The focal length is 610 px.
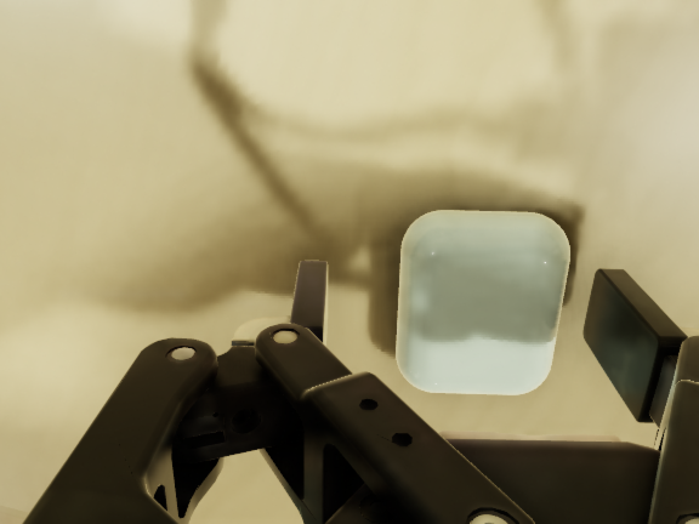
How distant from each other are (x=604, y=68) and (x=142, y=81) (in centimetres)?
11.6

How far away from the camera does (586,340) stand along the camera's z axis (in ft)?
0.537

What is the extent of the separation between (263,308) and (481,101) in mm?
85

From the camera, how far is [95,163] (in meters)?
0.166

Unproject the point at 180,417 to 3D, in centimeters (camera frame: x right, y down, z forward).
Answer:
(-2.8, 2.6, 10.1)

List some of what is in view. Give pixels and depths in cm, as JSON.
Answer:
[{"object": "white rounded case", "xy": [471, 274], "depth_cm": 15.2}]

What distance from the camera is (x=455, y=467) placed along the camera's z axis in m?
0.080

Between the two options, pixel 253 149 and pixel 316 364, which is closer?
pixel 316 364

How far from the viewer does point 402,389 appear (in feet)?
0.631

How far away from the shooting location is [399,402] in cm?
9.3

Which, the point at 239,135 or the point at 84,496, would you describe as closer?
the point at 84,496

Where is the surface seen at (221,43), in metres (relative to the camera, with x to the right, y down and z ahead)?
(-0.032, -0.054, 0.152)

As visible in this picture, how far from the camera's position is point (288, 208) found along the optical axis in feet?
0.554

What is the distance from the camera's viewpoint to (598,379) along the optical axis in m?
0.188

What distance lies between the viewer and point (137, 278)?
179 mm

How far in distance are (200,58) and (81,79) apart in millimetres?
32

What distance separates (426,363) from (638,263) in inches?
2.64

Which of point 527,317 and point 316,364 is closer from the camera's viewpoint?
point 316,364
